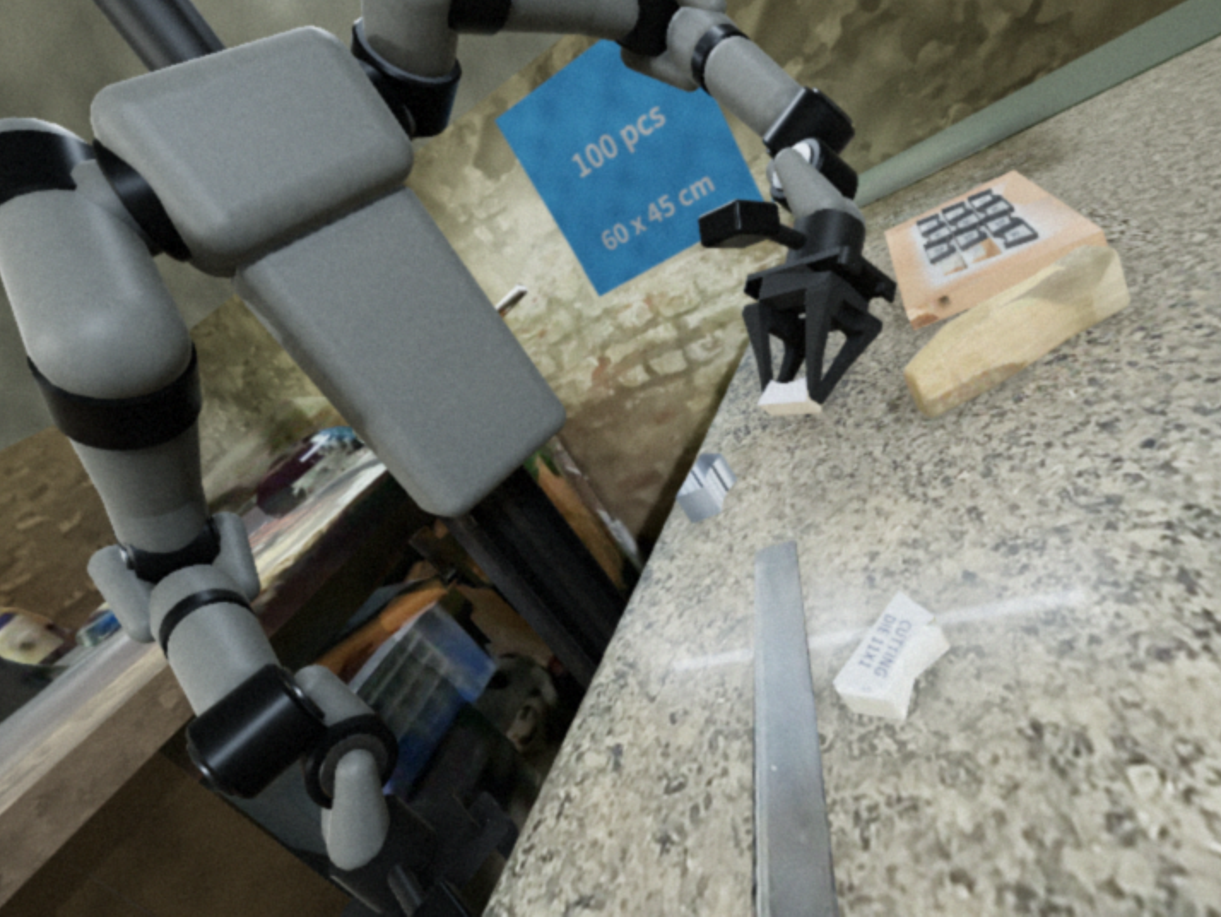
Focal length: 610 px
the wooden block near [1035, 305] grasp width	4.6 centimeters.
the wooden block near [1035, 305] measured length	14.0 centimeters.
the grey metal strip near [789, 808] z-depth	22.4 centimeters.
